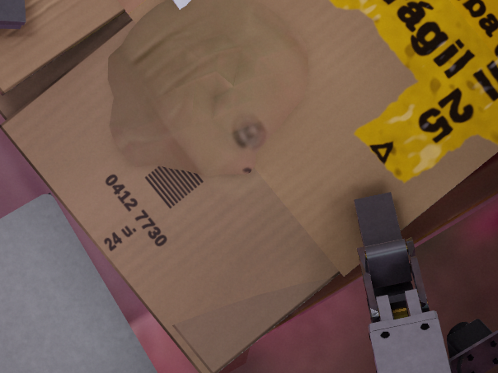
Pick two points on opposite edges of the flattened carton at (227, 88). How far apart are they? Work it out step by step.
Physical size ~ 12.0 cm
Edges: (110, 88), (305, 88)
Size in the image = 305 - 110 = 195 px
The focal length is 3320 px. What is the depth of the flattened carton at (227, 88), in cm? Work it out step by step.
Depth = focal length * physical size / size in the image = 3320 * 12.0 / 195 = 204.3 cm
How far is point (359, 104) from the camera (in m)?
2.02
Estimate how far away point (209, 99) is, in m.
2.01
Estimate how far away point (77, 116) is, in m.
2.03
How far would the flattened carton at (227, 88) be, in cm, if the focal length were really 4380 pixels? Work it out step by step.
Depth = focal length * physical size / size in the image = 4380 * 12.0 / 195 = 269.5 cm
